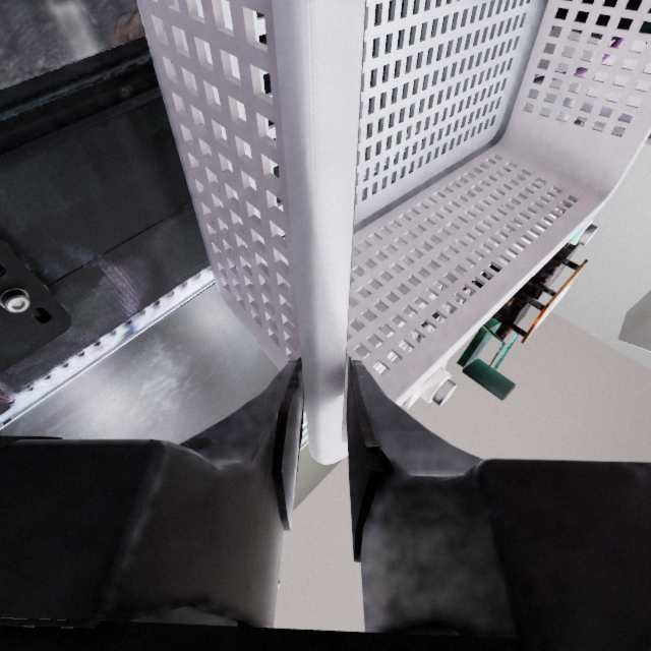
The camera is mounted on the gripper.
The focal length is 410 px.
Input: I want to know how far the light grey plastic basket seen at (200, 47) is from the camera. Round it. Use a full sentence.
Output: The estimated depth of the light grey plastic basket seen at (200, 47) from the camera is 0.11 m.
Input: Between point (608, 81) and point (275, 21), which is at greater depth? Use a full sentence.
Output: Of point (608, 81) and point (275, 21), the one farther from the camera is point (608, 81).
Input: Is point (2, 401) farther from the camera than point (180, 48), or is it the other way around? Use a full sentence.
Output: Out of point (2, 401) and point (180, 48), the one further from the camera is point (2, 401).
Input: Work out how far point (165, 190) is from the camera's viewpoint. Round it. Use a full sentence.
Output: Relative to the camera, point (165, 190) sits at a depth of 0.23 m.
